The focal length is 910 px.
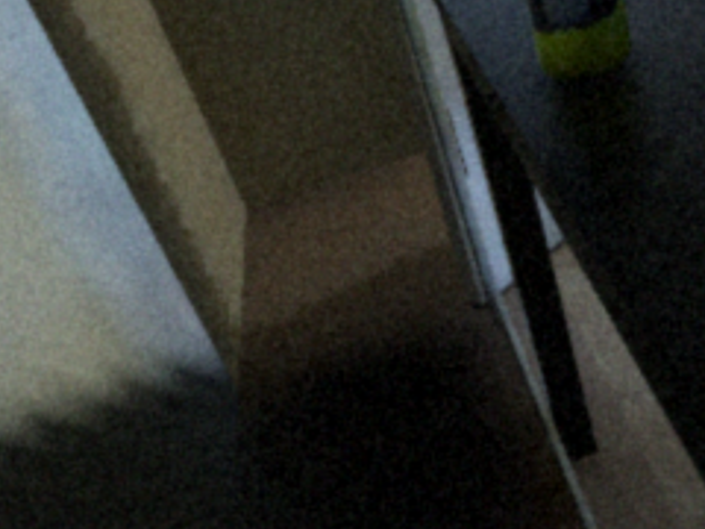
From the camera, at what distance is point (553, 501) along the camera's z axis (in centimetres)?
124.4

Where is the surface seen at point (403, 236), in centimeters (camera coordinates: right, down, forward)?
(11.8, -6.1, 206.1)

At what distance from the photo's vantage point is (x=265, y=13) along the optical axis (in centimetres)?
223.8

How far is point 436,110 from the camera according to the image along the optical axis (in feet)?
4.724

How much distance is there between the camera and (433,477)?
137.2 cm

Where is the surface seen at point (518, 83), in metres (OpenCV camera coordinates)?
(0.106, -0.114, 0.582)

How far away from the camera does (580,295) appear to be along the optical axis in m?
1.646

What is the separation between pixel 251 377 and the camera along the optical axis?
5.834ft

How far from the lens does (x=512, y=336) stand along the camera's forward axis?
1464mm

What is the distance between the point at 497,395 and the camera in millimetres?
1485

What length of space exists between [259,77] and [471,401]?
112.7 cm

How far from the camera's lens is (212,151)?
231.2cm

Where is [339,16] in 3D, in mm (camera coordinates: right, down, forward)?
(-21, -579, 2248)
